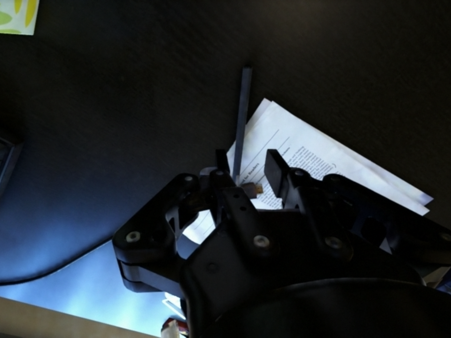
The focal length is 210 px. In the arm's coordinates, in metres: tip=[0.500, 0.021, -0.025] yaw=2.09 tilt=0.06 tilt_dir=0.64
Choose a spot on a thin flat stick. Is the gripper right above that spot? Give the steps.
Thin flat stick: at (245, 100)
Where the gripper would land: (233, 128)
Gap right in the picture ≈ 0.008 m
Gap up in the picture ≈ 0.034 m
Picture right, in the arm's axes = (cos(yaw), sin(yaw)) = (cos(2.09), sin(2.09)) = (-0.496, 0.868)
Picture up, in the arm's axes = (-sin(yaw), cos(yaw)) = (-0.868, -0.496)
Move = gap right * picture right + gap up * picture up = 0.008 * (-0.496, 0.868) + 0.034 * (-0.868, -0.496) = (-0.033, -0.010) m
Goal = tip + move = (0.500, 0.021) + (-0.033, -0.010) = (0.467, 0.011) m
Length of the move = sqrt((-0.033)^2 + (-0.010)^2) = 0.034 m
Lined up (within 0.02 m)? 0.034 >= 0.02, so no
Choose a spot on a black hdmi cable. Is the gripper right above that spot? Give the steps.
Black hdmi cable: at (40, 277)
Where the gripper would land: (233, 128)
Gap right in the picture ≈ -0.309 m
Gap up in the picture ≈ -0.265 m
Picture right, in the arm's axes = (cos(yaw), sin(yaw)) = (cos(2.09), sin(2.09)) = (-0.496, 0.868)
Picture up, in the arm's axes = (-sin(yaw), cos(yaw)) = (-0.868, -0.496)
Move = gap right * picture right + gap up * picture up = -0.309 * (-0.496, 0.868) + (-0.265) * (-0.868, -0.496) = (0.383, -0.137) m
Goal = tip + move = (0.500, 0.021) + (0.383, -0.137) = (0.883, -0.116) m
Length of the move = sqrt(0.383^2 + (-0.137)^2) = 0.407 m
Lined up (within 0.02 m)? 0.407 >= 0.02, so no
